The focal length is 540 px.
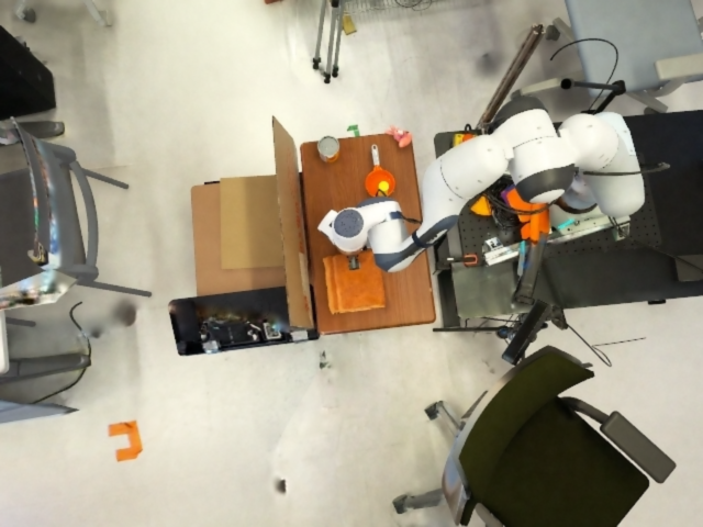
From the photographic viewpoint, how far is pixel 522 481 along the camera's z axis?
1757 mm

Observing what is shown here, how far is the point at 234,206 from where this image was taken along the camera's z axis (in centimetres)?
177.1

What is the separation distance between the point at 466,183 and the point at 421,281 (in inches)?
22.39

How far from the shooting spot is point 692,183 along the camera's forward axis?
5.547 feet

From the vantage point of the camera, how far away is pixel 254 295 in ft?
5.485

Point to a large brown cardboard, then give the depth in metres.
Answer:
(254,232), 1.755 metres

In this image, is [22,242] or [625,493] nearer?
[625,493]

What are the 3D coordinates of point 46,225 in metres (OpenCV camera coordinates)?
(-0.949, -0.118, 1.670)

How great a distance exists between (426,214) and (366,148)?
1.898ft

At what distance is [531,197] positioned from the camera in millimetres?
1043

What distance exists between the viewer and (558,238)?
1611 mm

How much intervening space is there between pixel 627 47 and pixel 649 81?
15.3 cm

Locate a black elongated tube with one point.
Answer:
(523, 287)

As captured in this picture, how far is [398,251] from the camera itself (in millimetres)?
1254

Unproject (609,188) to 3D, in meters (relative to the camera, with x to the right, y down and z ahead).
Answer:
(0.580, -0.169, 1.208)

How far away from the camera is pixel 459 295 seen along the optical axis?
1.633m

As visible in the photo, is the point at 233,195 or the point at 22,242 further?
the point at 22,242

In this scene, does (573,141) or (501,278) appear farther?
(501,278)

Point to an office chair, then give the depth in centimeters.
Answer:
(538, 472), 176.1 centimeters

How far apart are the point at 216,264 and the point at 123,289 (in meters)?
0.648
